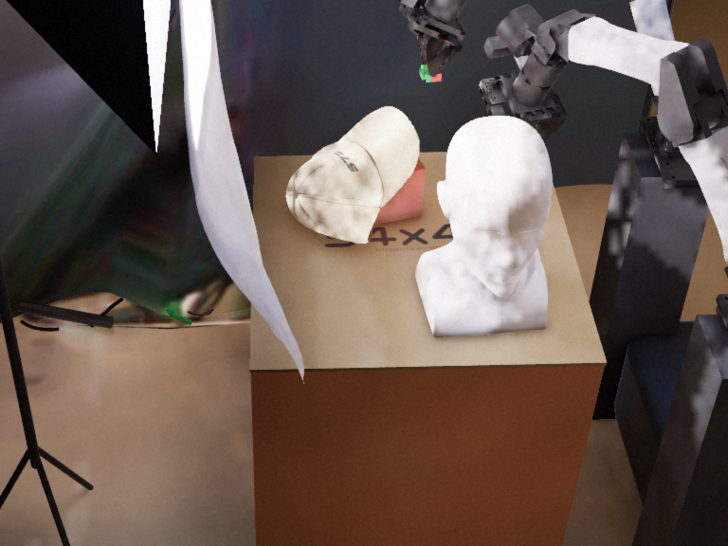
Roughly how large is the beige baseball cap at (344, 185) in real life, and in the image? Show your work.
Real size ≈ 24.4 cm
Edge pixels: (316, 231), (394, 107)
Size in pixels = √((394 - 316)² + (231 - 107)²) = 146 px
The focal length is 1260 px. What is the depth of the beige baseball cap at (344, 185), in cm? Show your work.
Distance = focal length × real size / size in pixels = 1260 × 24.4 / 146 = 210.6 cm
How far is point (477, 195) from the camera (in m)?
1.727
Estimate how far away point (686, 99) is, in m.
1.764
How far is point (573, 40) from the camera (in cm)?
189.6
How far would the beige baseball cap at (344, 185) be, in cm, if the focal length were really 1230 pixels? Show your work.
Distance = focal length × real size / size in pixels = 1230 × 24.4 / 146 = 205.6 cm
